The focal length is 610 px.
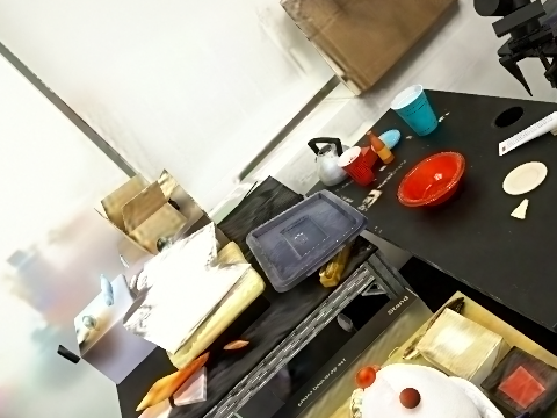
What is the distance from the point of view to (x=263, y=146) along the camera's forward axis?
238.6 centimetres

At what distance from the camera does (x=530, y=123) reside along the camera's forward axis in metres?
1.46

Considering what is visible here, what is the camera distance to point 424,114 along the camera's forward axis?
169.2 centimetres

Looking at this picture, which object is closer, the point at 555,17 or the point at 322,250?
the point at 322,250

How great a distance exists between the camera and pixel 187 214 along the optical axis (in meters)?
1.79

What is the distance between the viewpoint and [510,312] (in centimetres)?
205.4

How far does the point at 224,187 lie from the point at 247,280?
38.67 inches

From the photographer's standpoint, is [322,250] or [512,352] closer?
[512,352]

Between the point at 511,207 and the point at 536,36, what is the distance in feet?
1.13

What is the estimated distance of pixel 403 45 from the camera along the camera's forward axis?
2.22m

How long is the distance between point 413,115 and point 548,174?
478 mm

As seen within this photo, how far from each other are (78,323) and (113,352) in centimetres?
21.5

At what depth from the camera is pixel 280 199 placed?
188.1 cm

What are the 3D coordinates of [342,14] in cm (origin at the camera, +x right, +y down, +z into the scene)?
(22.3, -67.3, 215.8)

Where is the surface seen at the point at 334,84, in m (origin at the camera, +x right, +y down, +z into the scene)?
(0.221, -0.489, 2.433)

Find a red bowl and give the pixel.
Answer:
[434, 180]

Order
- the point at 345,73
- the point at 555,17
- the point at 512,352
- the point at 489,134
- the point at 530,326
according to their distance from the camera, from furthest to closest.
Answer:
1. the point at 345,73
2. the point at 530,326
3. the point at 555,17
4. the point at 489,134
5. the point at 512,352

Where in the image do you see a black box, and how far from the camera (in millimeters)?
[542,408], 852 millimeters

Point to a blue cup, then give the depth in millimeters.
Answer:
[403,103], 1752 millimeters

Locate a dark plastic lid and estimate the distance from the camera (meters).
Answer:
[299, 250], 1.490 meters

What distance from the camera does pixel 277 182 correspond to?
6.495ft
